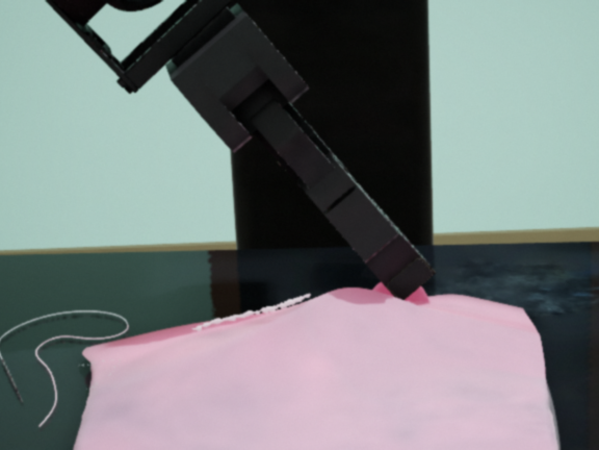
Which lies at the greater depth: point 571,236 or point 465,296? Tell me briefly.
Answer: Point 571,236, by depth.
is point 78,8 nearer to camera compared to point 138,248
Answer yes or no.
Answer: Yes
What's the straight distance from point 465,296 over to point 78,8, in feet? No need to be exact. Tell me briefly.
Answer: Close to 1 foot.
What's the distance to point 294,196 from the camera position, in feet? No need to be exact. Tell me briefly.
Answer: It's roughly 5 feet from the lens.
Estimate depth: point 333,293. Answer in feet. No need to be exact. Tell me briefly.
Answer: The camera is 4 feet from point 333,293.
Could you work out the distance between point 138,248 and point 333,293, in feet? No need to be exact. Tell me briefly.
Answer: It's about 6 feet.
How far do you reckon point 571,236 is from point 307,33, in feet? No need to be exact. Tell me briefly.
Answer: Approximately 5 feet.
